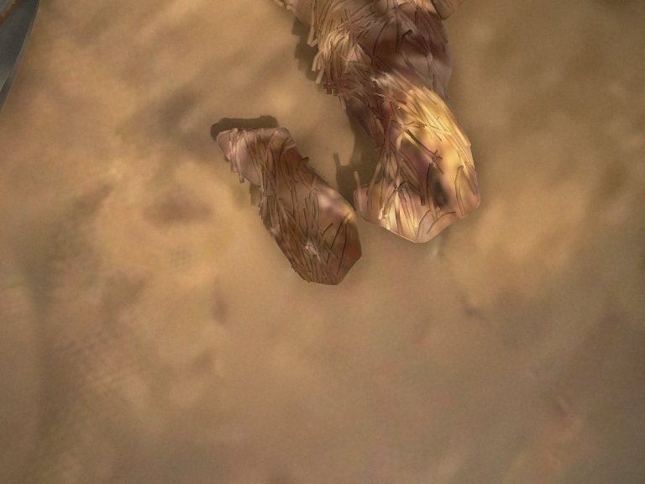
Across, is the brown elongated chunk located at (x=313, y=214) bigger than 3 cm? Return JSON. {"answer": false}
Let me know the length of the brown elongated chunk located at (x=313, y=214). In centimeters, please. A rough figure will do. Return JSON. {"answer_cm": 4}
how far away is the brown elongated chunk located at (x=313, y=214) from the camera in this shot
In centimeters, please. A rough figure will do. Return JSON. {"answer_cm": 17}
